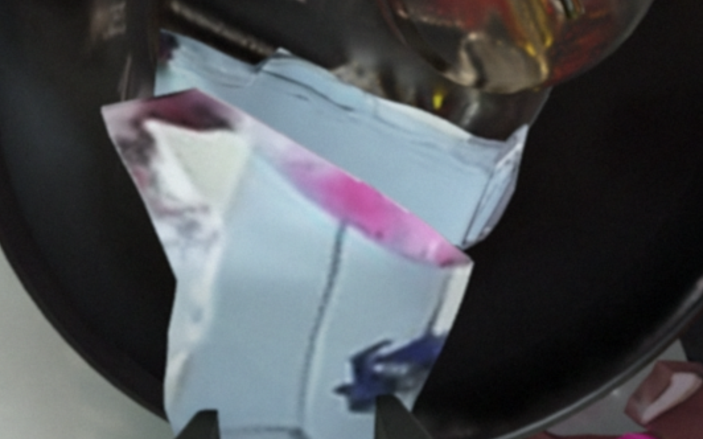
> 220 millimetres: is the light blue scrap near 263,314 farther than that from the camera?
Nope
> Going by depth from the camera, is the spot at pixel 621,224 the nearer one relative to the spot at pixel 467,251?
Yep
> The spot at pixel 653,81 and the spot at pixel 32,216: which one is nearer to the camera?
The spot at pixel 32,216
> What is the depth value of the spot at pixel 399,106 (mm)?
175 millimetres
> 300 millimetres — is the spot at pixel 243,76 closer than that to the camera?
Yep
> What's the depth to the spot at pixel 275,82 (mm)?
170 millimetres
